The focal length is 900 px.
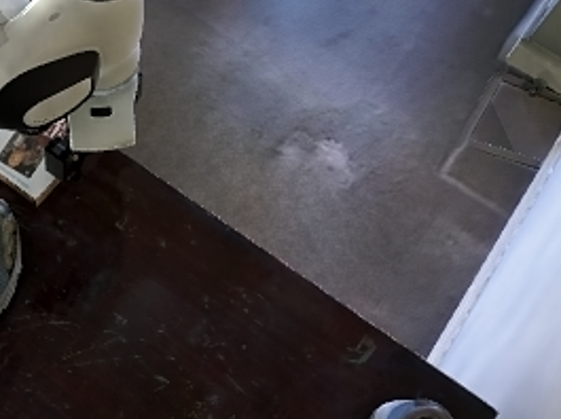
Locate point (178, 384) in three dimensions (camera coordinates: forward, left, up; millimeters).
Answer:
(967, 111, -189)

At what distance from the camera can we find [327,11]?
218.0 cm

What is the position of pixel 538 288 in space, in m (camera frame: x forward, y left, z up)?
(1.467, -0.397, -0.124)

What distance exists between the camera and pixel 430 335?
189.6 centimetres

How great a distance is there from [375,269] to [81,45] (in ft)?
4.152

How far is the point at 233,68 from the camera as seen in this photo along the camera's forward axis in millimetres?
2066

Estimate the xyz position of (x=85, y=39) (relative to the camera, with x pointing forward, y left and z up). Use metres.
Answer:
(0.746, 0.165, 0.145)

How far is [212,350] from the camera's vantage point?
990 millimetres

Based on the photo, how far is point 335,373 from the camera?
3.302 feet

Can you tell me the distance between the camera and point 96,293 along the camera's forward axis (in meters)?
0.989

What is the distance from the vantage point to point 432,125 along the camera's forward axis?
6.905 feet

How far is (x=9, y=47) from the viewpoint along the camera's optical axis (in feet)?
2.377

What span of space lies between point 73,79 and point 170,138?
1.215 m

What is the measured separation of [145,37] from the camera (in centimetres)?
205.5

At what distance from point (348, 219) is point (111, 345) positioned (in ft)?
3.471

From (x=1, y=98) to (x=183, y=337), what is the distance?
37.3cm
